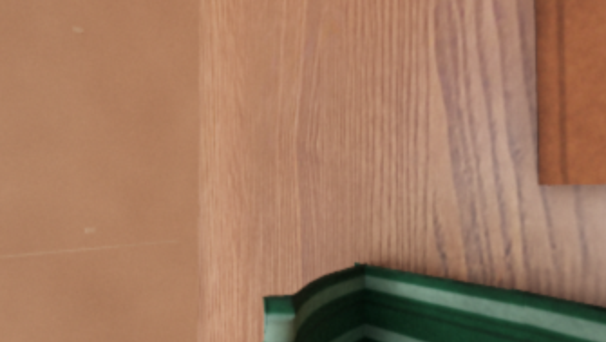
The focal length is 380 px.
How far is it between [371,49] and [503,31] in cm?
7.0

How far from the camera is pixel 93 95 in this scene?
0.314m

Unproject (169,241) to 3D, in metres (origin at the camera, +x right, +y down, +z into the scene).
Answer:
(-0.129, 0.068, 0.353)

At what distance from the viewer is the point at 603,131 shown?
12.7 cm

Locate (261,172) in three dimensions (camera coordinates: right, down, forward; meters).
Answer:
(-0.034, 0.002, 0.295)

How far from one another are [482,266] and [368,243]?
63 mm

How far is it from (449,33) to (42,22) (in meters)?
0.297

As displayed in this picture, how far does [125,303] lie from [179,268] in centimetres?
5.6

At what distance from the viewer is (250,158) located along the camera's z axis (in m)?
0.307

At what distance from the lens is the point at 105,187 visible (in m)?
0.318

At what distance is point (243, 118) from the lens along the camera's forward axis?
31.7 centimetres

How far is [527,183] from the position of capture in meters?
0.158

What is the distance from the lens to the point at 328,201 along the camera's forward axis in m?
0.240

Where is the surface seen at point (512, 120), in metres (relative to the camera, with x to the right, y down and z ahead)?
(0.086, -0.020, 0.163)

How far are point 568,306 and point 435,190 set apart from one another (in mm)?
69

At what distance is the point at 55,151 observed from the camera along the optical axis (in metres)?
0.294

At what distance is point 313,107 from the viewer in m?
0.253

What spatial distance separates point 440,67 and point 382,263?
0.341 ft
